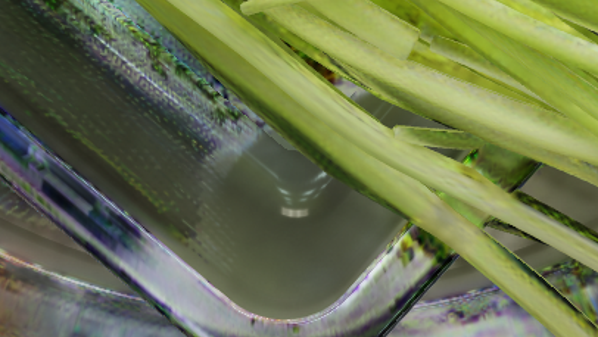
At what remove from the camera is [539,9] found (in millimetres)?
192

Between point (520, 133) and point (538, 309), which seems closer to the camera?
point (520, 133)

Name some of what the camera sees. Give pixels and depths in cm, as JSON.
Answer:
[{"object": "green stalk", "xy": [516, 209], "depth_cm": 22.1}]

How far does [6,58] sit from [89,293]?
6.3 cm

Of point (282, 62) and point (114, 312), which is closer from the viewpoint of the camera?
point (282, 62)

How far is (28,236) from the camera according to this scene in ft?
0.907

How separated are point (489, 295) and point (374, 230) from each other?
0.122ft

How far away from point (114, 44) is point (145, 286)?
83 mm

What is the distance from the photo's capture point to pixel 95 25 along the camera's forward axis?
28.3 cm

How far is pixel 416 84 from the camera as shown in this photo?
0.659ft

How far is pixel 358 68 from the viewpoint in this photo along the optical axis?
0.670 ft

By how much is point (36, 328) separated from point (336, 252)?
79 millimetres

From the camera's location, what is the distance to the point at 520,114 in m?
0.198

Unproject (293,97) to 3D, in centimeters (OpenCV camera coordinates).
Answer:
(-0.1, -1.5, 21.1)

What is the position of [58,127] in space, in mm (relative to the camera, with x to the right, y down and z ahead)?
(-58, -10, 241)

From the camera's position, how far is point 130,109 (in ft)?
0.901

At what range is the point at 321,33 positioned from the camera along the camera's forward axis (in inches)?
7.98

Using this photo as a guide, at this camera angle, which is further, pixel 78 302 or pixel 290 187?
pixel 290 187
